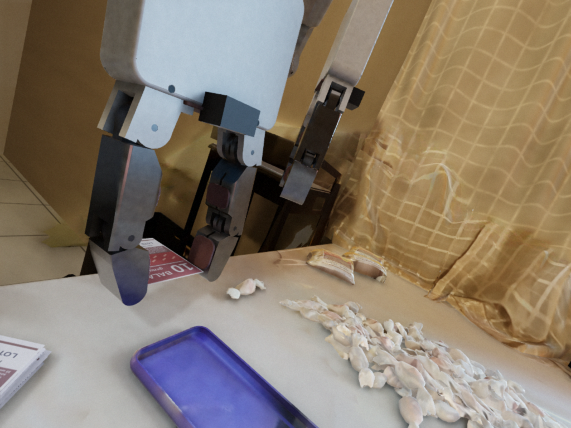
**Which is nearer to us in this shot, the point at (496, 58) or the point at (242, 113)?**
point at (242, 113)

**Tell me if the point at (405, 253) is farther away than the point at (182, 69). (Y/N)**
Y.

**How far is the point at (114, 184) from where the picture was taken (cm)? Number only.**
19.9

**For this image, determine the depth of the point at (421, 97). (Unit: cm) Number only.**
79.1

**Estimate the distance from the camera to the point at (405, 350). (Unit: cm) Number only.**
39.5

